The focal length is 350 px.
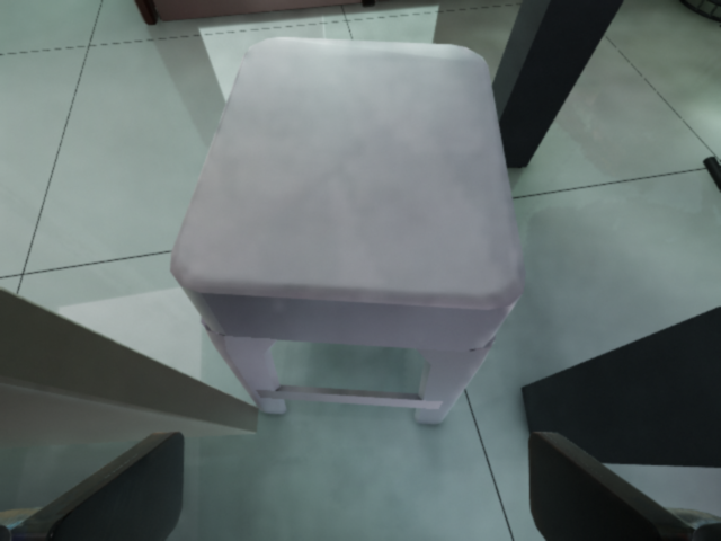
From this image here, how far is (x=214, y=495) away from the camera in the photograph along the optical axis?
0.525m

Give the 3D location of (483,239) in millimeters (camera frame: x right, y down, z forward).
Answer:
(89, -22, 250)

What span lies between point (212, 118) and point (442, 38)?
0.751 meters

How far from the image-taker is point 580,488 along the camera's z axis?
0.215ft

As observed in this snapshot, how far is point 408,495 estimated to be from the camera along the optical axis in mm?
527

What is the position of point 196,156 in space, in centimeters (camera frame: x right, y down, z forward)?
(-40.2, -28.1, 85.2)

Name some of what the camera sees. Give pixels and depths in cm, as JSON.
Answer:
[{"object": "stool", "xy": [350, 179], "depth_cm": 27.5}]

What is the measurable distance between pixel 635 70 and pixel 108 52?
5.175ft

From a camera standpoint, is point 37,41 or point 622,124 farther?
point 37,41

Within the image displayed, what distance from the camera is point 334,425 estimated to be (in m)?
0.572

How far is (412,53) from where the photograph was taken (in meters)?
0.355

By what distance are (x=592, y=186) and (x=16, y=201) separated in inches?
52.01

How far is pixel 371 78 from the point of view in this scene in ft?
1.100

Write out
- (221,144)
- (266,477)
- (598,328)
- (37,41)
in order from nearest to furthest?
(221,144)
(266,477)
(598,328)
(37,41)

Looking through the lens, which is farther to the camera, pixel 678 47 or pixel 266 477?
pixel 678 47

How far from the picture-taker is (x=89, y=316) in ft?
2.154

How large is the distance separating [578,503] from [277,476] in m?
0.571

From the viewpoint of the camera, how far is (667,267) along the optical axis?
71.6 centimetres
